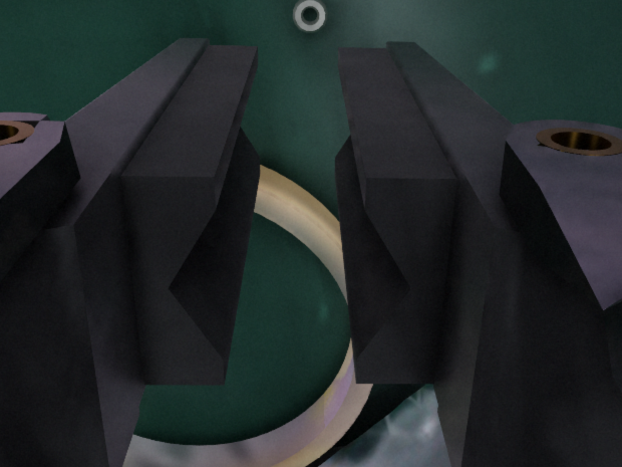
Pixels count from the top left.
I need to know if the small ring at [319, 6] is closer than 31 cm to the camera.
[1] No
[2] Yes

[2]

Is it more than 32 cm from the camera to the spot at pixel [321, 117]?
[1] No
[2] Yes

[1]

How far away does the spot at pixel [386, 358] sit from the point where this was shot?
[1] 12.4 cm
[2] 3.3 cm
[3] 1.7 cm
[4] 6.4 cm

[4]

I'm trying to figure out if the spot at pixel [261, 61] or the spot at pixel [90, 134] is closer to the camera. Which?
[1] the spot at pixel [261, 61]
[2] the spot at pixel [90, 134]

[2]

Is the spot at pixel [496, 46] or is the spot at pixel [276, 362] the farther one from the camera?
[1] the spot at pixel [496, 46]
[2] the spot at pixel [276, 362]

[2]

Is the spot at pixel [9, 85] in excess of 7.7 cm from the lens?
[1] Yes
[2] No

[1]

